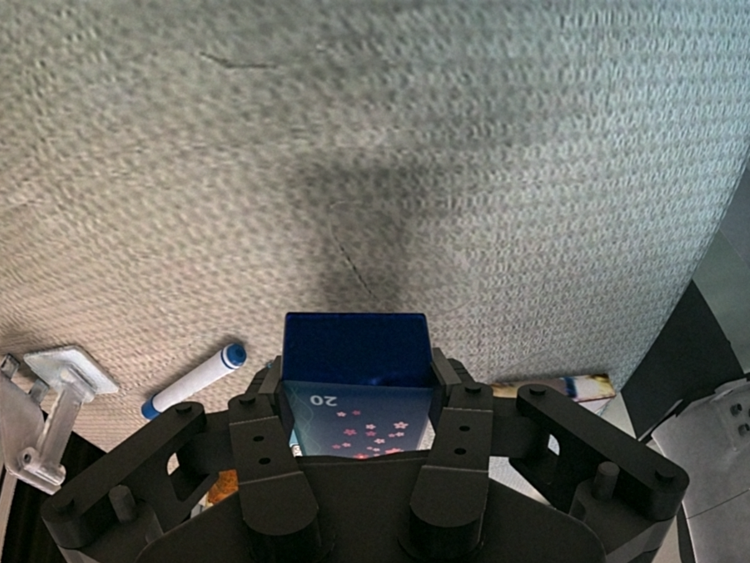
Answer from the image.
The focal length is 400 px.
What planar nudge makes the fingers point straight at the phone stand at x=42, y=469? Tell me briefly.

To face the phone stand at x=42, y=469 head-on, the hand should translate 221mm left and 99mm down.

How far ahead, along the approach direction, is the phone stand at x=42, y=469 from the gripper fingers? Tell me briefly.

The approach-axis offset between the TCP and the phone stand at x=42, y=469 is 34mm.

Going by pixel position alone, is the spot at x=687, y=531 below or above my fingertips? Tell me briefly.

The spot at x=687, y=531 appears below the fingertips in the picture.

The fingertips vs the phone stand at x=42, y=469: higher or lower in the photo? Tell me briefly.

The fingertips are higher in the photo.

